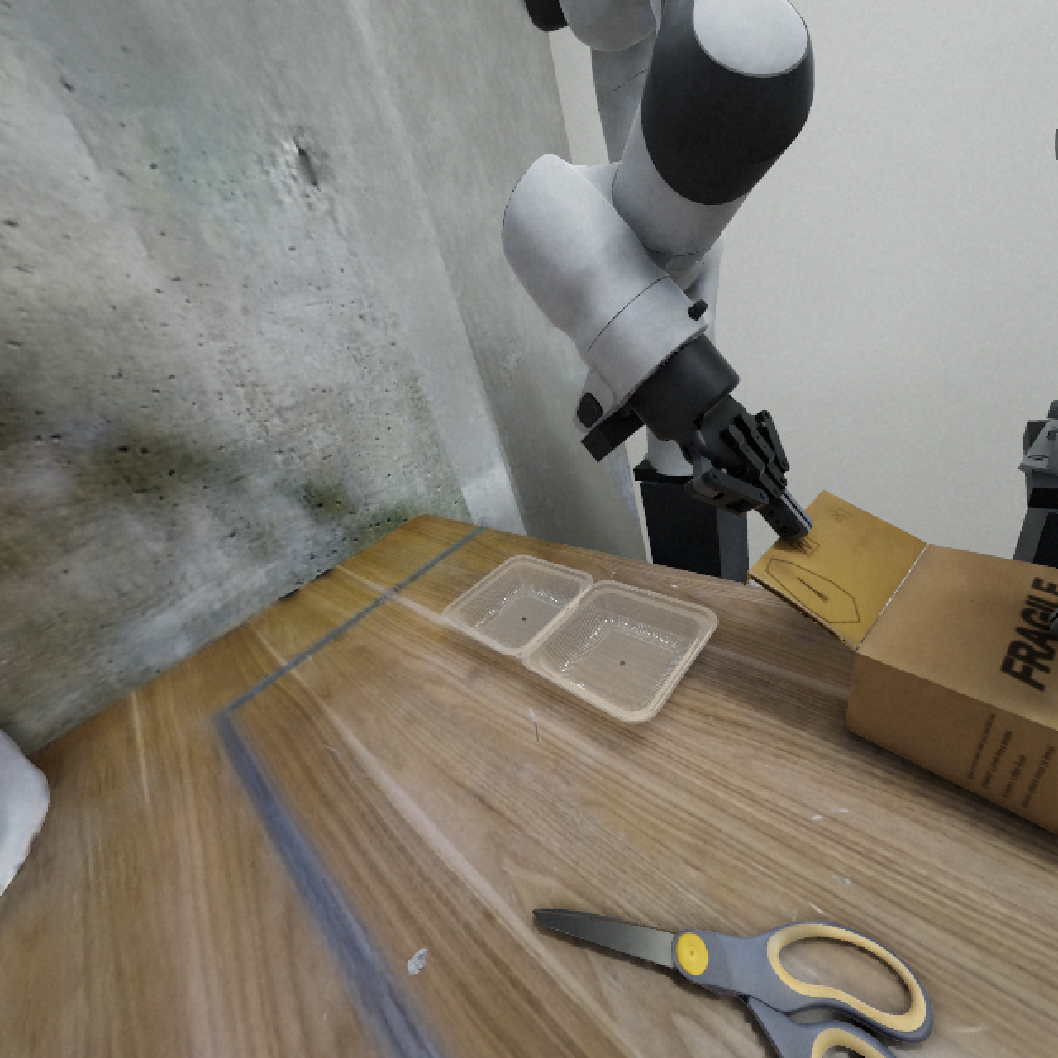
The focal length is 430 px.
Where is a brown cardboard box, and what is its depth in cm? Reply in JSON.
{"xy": [982, 624], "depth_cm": 27.9}
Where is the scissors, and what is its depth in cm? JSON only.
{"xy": [698, 951], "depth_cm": 23.8}
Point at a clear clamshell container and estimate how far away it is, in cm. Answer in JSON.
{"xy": [624, 617], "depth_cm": 49.2}
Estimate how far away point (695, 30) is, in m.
0.23
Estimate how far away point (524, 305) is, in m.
1.12
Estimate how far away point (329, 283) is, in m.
0.78
